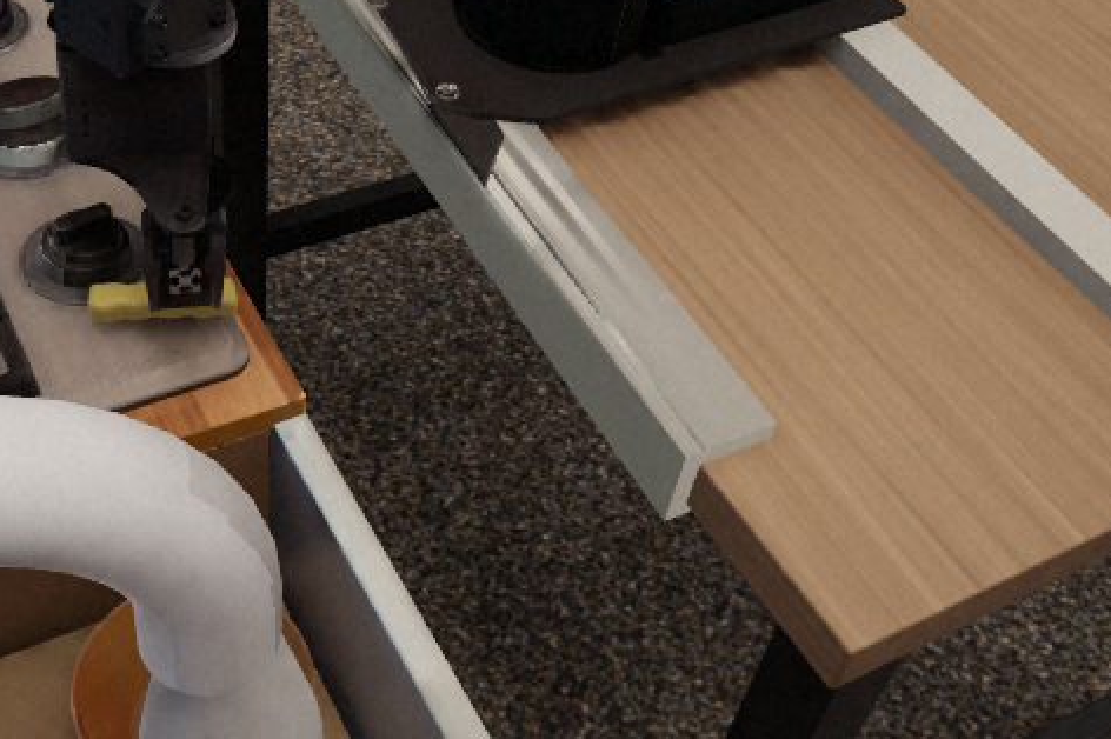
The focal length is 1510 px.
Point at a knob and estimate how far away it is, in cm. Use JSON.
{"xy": [92, 250], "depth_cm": 55.6}
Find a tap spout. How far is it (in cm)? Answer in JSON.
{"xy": [191, 596], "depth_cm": 23.7}
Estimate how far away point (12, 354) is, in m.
0.524
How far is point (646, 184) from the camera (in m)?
0.648
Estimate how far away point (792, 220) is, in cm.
64.0
